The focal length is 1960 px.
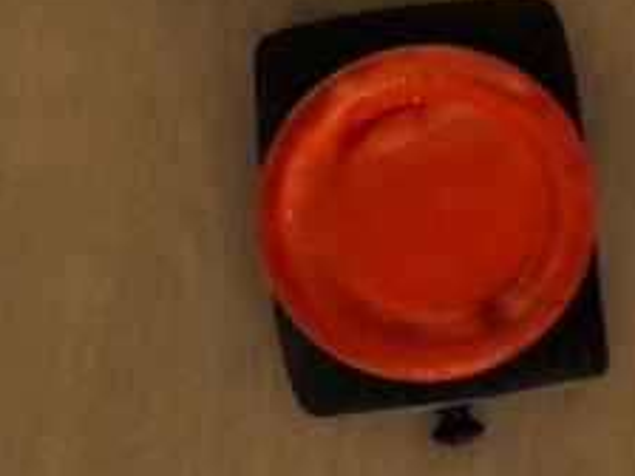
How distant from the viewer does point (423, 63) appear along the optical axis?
0.816m

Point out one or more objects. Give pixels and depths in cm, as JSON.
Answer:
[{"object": "red plate", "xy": [375, 199], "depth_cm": 82.7}]

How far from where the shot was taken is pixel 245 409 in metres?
0.912

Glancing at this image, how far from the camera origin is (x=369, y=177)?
0.827 m

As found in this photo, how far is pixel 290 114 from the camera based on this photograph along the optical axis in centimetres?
82.5

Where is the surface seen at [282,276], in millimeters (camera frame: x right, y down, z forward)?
(-15, 16, 819)

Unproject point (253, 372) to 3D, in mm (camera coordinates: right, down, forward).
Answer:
(-29, 62, 912)

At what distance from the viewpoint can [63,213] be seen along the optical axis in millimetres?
917

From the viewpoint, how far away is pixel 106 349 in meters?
0.916

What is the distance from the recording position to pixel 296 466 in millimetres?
911

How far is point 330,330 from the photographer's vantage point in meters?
0.817
